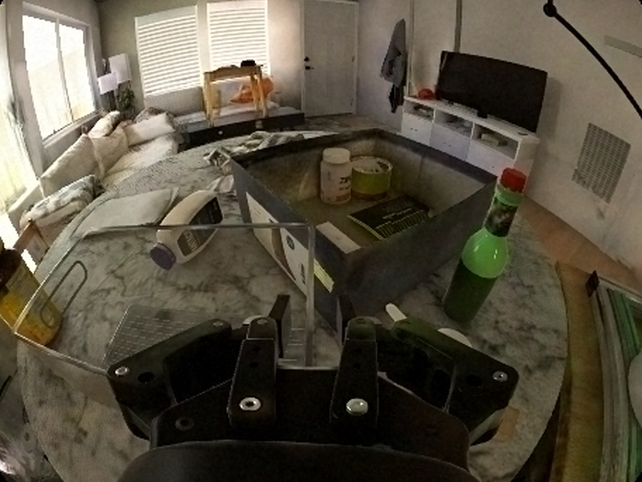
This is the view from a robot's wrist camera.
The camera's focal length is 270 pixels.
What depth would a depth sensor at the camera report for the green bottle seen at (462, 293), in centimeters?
roughly 26.1 centimetres

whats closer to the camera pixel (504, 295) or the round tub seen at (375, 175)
pixel (504, 295)

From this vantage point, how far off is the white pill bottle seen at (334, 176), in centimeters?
roughly 45.4 centimetres

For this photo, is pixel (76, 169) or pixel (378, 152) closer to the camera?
pixel (378, 152)

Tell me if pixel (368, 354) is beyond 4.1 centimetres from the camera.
yes

